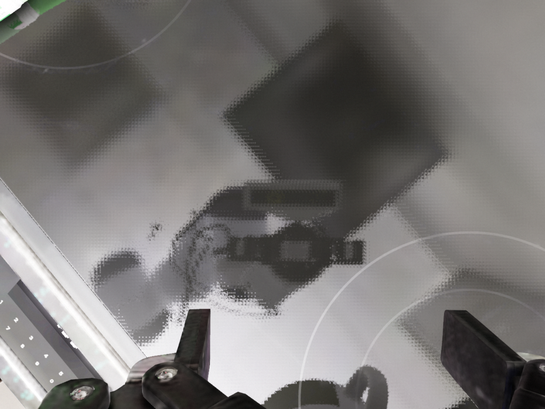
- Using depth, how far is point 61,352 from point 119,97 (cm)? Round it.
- about 19 cm
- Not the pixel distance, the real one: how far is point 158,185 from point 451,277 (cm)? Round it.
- about 21 cm
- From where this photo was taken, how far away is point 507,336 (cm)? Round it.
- about 29 cm
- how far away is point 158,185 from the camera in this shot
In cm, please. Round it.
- about 29 cm
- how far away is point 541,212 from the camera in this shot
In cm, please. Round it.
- about 29 cm
